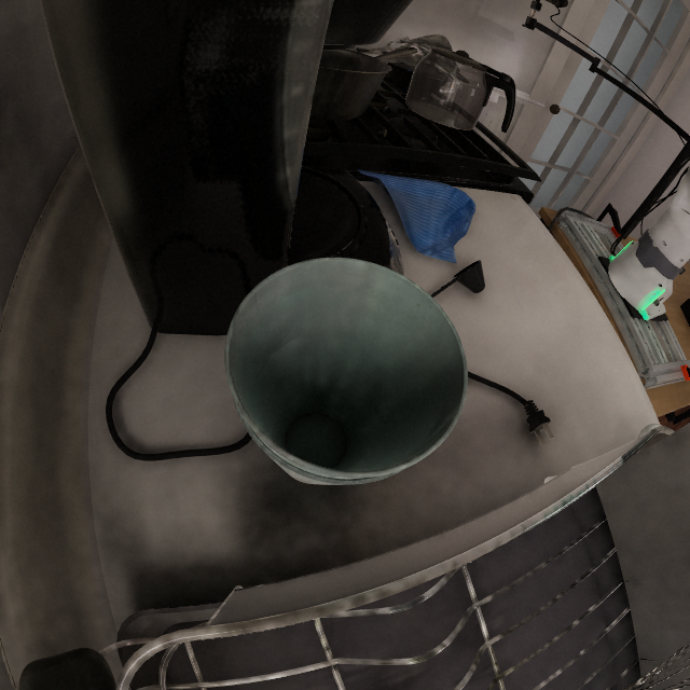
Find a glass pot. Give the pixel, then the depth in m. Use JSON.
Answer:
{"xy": [451, 78], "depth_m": 0.443}

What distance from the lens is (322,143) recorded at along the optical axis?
0.392 metres

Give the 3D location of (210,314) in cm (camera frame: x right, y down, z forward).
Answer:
(-10.3, -2.4, 25.1)

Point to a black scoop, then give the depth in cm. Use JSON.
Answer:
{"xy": [471, 276], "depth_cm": 33.6}

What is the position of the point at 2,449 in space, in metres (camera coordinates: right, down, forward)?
(-0.195, 0.059, 0.122)

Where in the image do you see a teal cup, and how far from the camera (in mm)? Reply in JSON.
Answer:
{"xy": [299, 342], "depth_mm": 176}

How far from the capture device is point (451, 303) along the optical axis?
1.125ft

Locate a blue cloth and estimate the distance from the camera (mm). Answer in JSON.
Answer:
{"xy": [433, 223], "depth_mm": 397}

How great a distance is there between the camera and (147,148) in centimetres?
13.0

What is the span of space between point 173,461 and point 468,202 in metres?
0.449

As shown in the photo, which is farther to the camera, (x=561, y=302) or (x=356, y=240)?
(x=561, y=302)

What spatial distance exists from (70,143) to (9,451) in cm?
31.1

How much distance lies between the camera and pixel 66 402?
0.209 m

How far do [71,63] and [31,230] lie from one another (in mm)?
182

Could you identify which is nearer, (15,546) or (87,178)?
(15,546)

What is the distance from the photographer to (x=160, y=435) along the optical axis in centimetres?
22.5

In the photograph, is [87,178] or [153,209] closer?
[153,209]

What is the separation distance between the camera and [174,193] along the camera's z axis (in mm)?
157

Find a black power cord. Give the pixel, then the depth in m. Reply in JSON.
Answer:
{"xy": [220, 450], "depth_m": 0.225}

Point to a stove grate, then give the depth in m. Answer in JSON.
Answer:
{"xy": [356, 151], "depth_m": 0.406}

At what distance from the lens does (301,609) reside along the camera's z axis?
9.4cm

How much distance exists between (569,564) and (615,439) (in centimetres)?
16.2

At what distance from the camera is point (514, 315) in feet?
1.161
